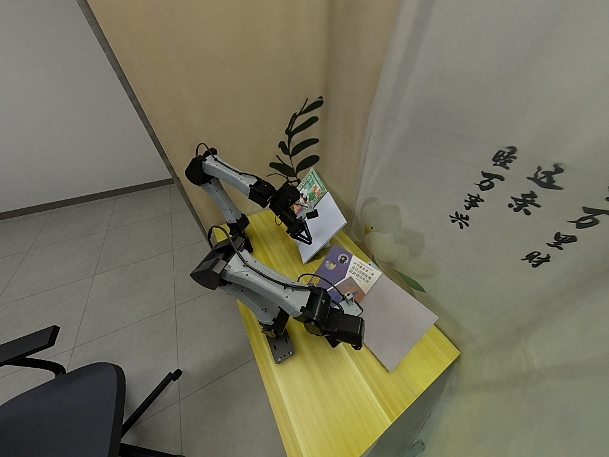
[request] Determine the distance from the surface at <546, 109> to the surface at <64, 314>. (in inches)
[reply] 101 inches
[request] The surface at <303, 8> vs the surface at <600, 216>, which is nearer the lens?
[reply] the surface at <600, 216>
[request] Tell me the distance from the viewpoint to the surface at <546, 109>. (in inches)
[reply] 12 inches
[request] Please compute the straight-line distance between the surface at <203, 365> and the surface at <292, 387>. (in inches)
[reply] 38 inches
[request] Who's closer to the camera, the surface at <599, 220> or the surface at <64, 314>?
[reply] the surface at <599, 220>
